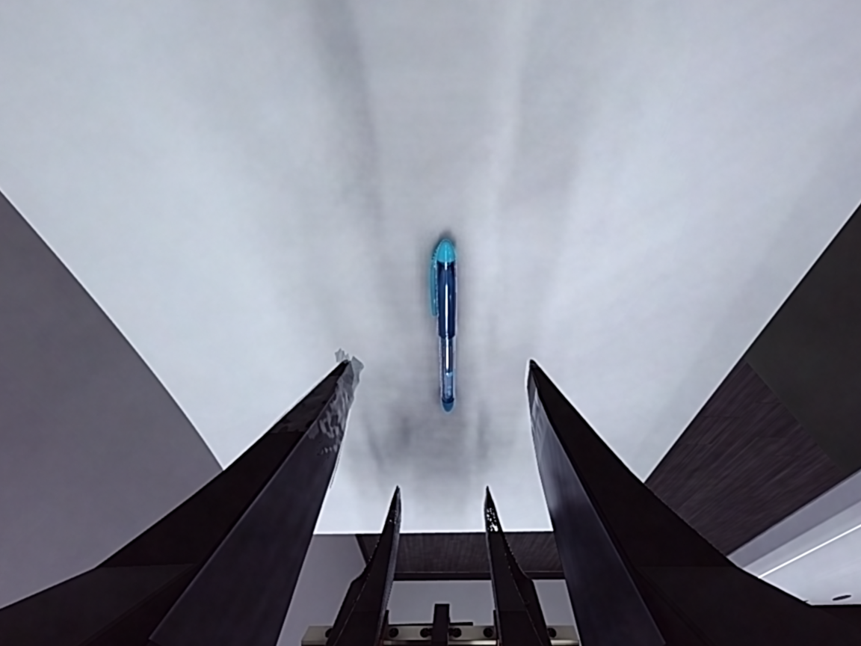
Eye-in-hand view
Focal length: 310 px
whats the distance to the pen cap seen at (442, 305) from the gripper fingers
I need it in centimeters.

7.3 centimetres.

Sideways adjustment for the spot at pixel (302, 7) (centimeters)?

Left: 5.1 centimetres.

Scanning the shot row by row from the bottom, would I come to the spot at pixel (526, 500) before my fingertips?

Yes.

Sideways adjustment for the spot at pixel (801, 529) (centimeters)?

Right: 26.9 centimetres.

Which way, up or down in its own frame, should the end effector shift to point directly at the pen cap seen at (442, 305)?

Down.

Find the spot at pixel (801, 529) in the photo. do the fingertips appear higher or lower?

Higher.

